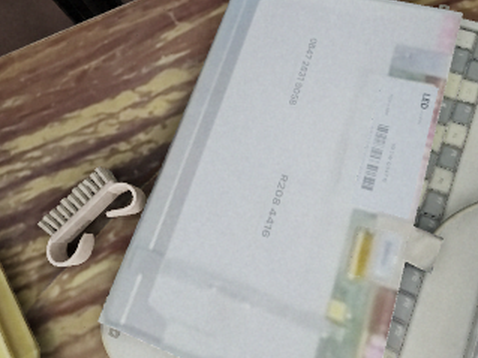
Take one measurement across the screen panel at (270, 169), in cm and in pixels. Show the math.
True size ≈ 15.8 cm
Edge pixels: (175, 131), (441, 240)
Size in pixels = √((441 − 175)² + (240 − 131)²) = 287 px
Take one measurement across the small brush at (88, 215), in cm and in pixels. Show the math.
True size ≈ 6.0 cm
Edge pixels: (46, 254), (125, 182)
Size in pixels = √((125 − 46)² + (254 − 182)²) = 107 px
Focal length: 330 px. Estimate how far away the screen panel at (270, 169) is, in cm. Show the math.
Depth = focal length × true size ÷ size in pixels = 330 × 15.8 ÷ 287 = 18.2 cm
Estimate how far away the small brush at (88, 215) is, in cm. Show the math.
Depth = focal length × true size ÷ size in pixels = 330 × 6.0 ÷ 107 = 18.5 cm
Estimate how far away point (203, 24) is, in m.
0.237
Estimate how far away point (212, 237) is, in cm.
18.0
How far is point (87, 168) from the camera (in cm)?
21.7
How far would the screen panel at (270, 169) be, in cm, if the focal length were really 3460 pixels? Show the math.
Depth = focal length × true size ÷ size in pixels = 3460 × 15.8 ÷ 287 = 190.5 cm
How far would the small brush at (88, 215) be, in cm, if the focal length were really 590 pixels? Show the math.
Depth = focal length × true size ÷ size in pixels = 590 × 6.0 ÷ 107 = 33.1 cm
